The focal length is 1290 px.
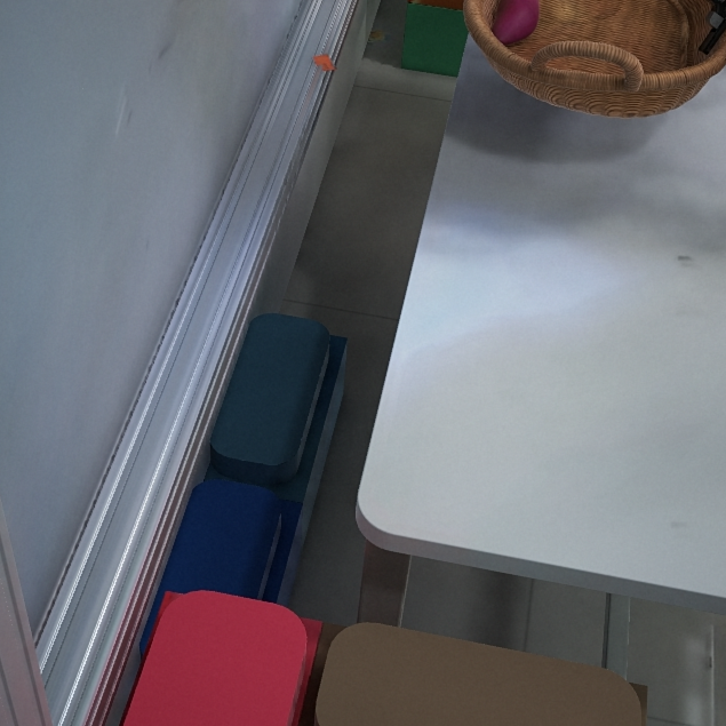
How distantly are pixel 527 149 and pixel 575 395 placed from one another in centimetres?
36.5

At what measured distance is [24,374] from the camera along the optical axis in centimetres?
89.0

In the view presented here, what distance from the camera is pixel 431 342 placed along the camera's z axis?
3.958ft

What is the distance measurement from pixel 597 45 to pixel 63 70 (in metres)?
0.532

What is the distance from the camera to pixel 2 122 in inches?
30.45

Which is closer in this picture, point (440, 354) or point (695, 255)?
point (440, 354)

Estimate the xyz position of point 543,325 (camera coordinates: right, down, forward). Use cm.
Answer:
(17.3, -3.6, 123.2)

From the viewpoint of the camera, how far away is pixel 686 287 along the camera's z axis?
1.282m

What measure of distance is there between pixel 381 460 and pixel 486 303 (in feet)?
0.742

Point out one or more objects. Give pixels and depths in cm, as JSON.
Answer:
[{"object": "block", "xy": [273, 417], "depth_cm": 165.3}]

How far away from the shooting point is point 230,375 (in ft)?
5.536

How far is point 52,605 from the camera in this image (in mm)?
1055

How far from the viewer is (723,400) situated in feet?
3.868

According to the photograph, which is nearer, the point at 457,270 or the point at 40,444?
the point at 40,444

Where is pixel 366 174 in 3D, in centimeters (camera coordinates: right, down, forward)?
(0.6, -33.3, 226.7)

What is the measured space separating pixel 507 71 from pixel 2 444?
2.173 feet

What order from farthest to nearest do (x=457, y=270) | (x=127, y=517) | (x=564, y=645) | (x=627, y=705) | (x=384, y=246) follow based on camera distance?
1. (x=384, y=246)
2. (x=564, y=645)
3. (x=457, y=270)
4. (x=127, y=517)
5. (x=627, y=705)

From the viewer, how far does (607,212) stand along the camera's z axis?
4.448 feet
